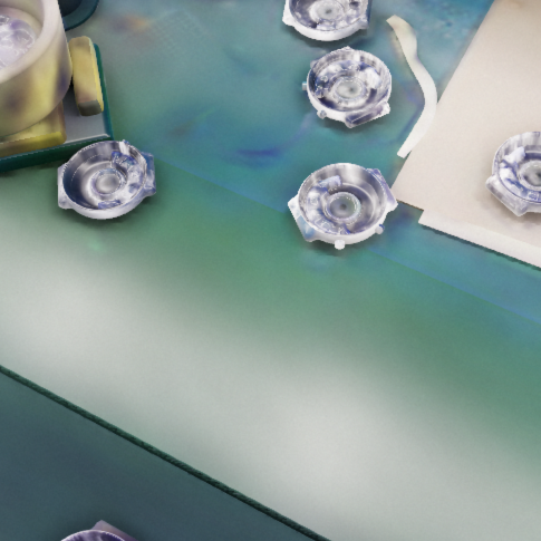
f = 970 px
sensor-to-spot at pixel (x=197, y=164) distance	508 mm.
the spot at pixel (x=174, y=160) camera range	511 mm.
the spot at pixel (x=197, y=164) to the spot at pixel (x=174, y=160) straight line	13 mm.
which nearer the spot at pixel (x=139, y=467) vs the spot at pixel (x=254, y=32)	The spot at pixel (x=139, y=467).
the spot at pixel (x=57, y=490) camera range	430 mm.
the spot at pixel (x=218, y=176) z distance from camera	503 mm.
depth reading for the spot at pixel (x=421, y=267)	466 mm.
